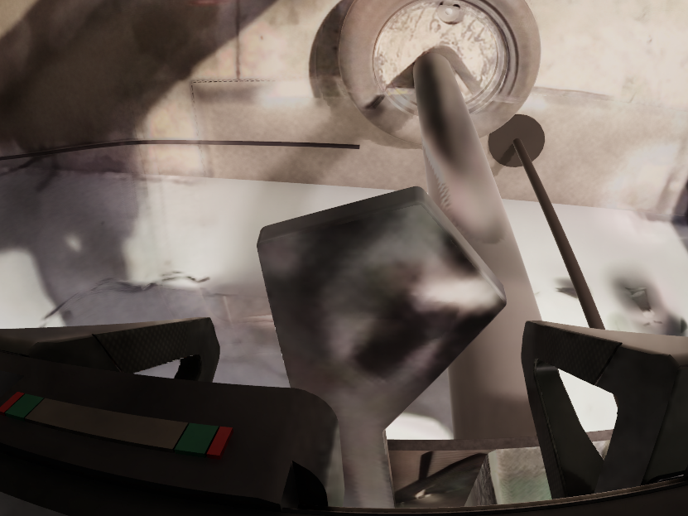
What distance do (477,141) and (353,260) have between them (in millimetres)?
609

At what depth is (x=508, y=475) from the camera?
0.230 m

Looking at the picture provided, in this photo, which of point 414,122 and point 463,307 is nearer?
point 463,307

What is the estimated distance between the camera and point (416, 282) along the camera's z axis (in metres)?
0.153

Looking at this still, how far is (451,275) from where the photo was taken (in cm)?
15.0

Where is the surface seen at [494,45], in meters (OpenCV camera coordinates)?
(0.360, -0.518, 1.060)

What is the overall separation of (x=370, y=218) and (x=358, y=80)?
107.3cm

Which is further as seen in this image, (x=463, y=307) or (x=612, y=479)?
(x=463, y=307)

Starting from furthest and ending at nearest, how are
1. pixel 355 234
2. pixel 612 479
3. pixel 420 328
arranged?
pixel 420 328 > pixel 355 234 > pixel 612 479

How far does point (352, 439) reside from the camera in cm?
22.4

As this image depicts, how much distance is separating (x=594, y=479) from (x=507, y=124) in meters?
1.387

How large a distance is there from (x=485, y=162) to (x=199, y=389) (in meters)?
0.640

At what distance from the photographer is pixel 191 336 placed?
126 millimetres

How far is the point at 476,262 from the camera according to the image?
0.148 meters

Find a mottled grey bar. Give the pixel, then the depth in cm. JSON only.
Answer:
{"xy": [408, 309], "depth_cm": 16.2}

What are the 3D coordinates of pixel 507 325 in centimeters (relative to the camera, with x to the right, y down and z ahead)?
(13.5, 5.7, 38.5)

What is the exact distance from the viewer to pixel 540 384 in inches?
4.65

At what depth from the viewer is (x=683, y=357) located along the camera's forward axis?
58 mm
